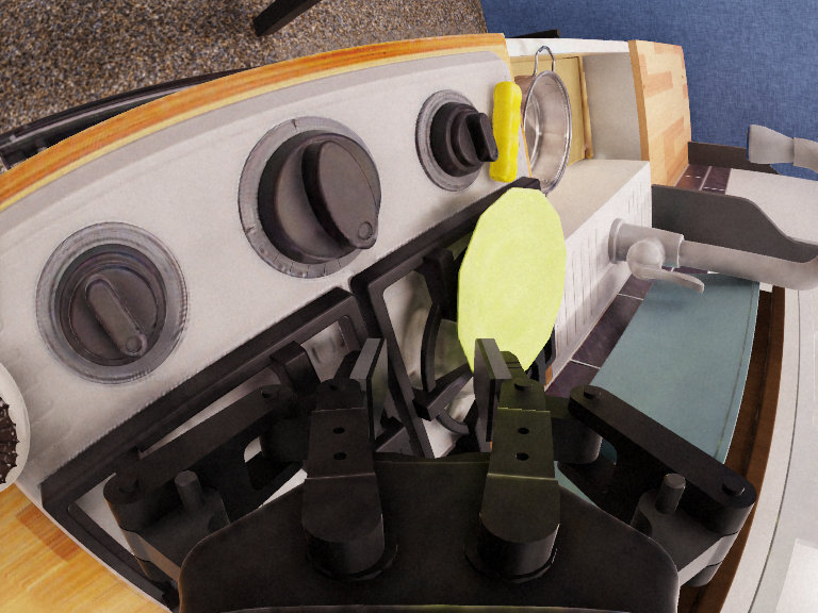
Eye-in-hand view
Image up/down needed from the gripper axis for the green plate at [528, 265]	Up
in-hand camera vertical offset from the gripper's centerline to the tap lever	0.4 cm up
forward reach from the jaw tips to the spot at [514, 174]	8.1 cm
TCP delta to the faucet seen at [716, 257]	27.1 cm right, 2.0 cm up, 19.1 cm forward
